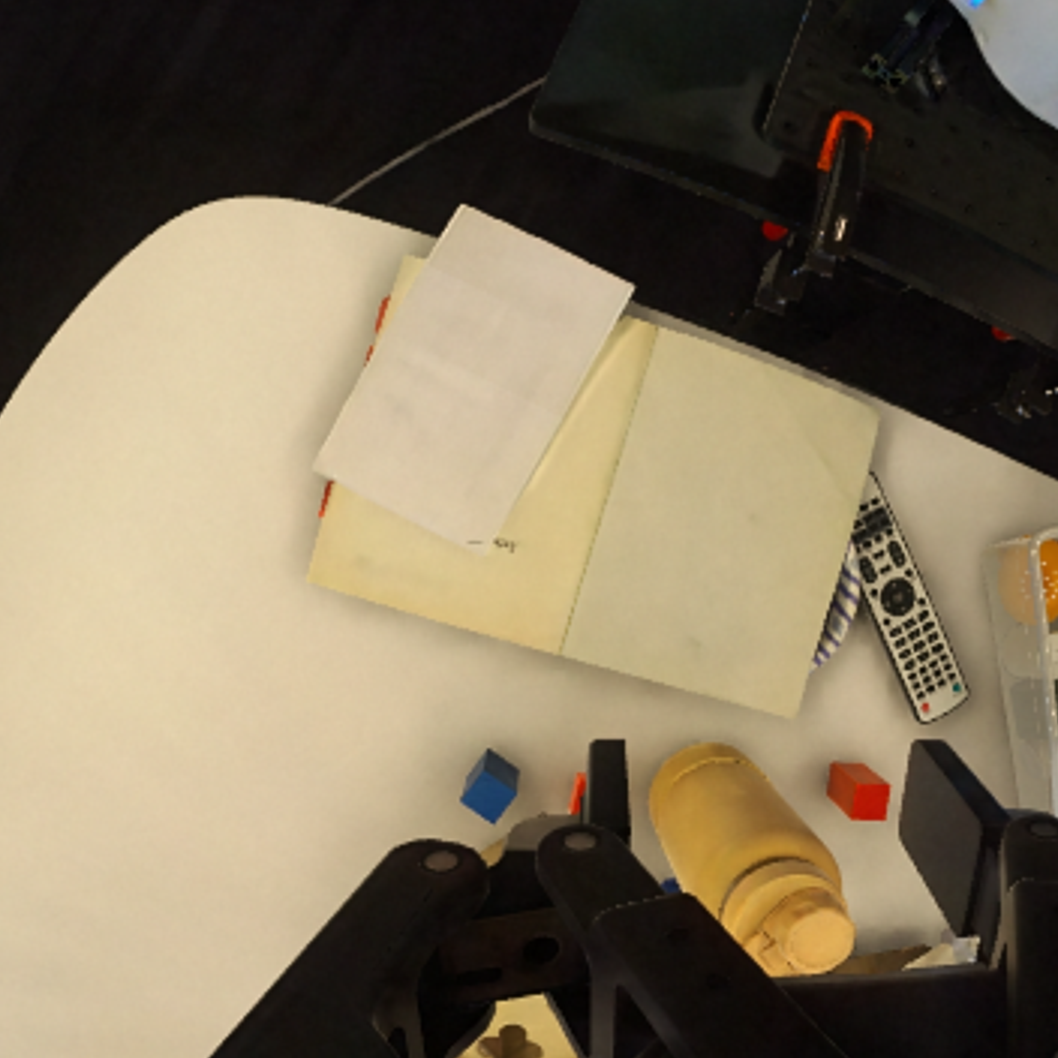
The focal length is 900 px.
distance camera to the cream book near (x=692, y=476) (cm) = 62
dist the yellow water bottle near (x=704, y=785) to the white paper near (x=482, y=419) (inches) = 11
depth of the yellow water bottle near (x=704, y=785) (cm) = 59
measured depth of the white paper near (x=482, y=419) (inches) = 24
